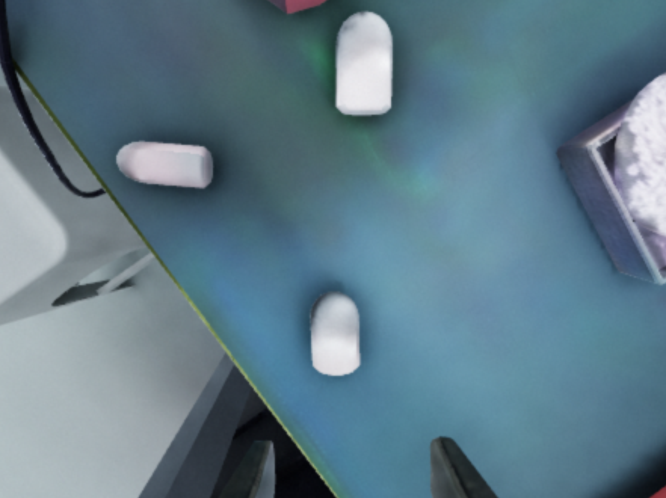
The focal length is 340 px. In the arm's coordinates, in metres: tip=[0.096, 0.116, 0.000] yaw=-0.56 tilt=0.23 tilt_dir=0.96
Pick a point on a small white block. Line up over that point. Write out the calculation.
Small white block: at (372, 65)
Going straight down, the gripper lands at: (344, 355)
Gap right in the image ≈ 0.010 m
Gap up in the image ≈ 0.112 m
Image right, in the arm's axes = (cos(yaw), sin(yaw)) = (cos(-0.56), sin(-0.56)) = (0.847, -0.531)
Image up, in the arm's axes = (-sin(yaw), cos(yaw)) = (0.531, 0.847)
Move = gap right × image right + gap up × image up = 0.010 × (0.847, -0.531) + 0.112 × (0.531, 0.847) = (0.068, 0.090) m
Goal = tip + move = (0.096, 0.116) + (0.068, 0.090) = (0.164, 0.206) m
Distance to move = √(0.068² + 0.090²) = 0.113 m
Lined up before moving (within 0.02 m)? 0.113 ≥ 0.02, so no
